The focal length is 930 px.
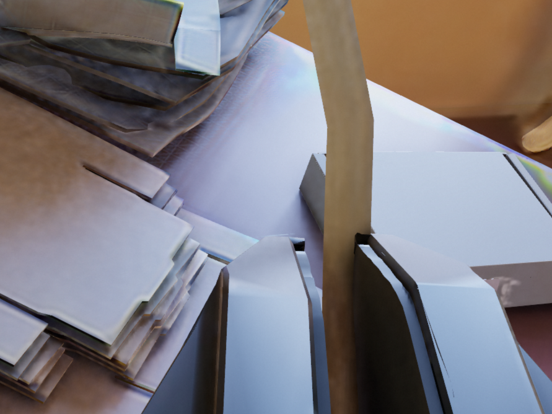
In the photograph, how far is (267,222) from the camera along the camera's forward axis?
457 mm

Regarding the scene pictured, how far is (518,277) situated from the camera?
0.46 meters

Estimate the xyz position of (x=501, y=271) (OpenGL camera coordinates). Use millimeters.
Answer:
(109, -31, -449)

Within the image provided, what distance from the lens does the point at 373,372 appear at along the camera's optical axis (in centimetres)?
9.2

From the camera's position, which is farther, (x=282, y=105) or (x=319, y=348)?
(x=282, y=105)

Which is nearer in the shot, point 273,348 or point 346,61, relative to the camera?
point 273,348

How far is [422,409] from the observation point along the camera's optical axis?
69 millimetres

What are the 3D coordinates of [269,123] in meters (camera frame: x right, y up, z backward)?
(-0.003, 0.047, -0.518)

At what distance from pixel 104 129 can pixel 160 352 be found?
0.12m

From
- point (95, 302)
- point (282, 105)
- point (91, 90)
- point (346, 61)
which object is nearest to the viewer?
point (346, 61)

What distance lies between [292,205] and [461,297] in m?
0.40

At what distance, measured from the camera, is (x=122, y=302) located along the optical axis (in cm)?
35.2

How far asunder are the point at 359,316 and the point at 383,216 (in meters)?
0.34

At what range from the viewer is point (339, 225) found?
109 mm

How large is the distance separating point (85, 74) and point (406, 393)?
1.282ft

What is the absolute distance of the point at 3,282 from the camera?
1.116 feet

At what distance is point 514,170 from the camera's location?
514 millimetres

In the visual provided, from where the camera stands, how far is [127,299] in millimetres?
354

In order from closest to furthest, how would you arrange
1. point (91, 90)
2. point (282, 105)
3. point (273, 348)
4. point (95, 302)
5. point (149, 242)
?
point (273, 348) < point (95, 302) < point (149, 242) < point (91, 90) < point (282, 105)

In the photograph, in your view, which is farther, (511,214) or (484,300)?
(511,214)

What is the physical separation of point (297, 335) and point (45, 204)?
1.037 feet

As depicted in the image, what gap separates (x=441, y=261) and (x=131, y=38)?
0.33m

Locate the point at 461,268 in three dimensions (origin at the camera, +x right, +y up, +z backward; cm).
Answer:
(1.7, -0.6, -8.8)
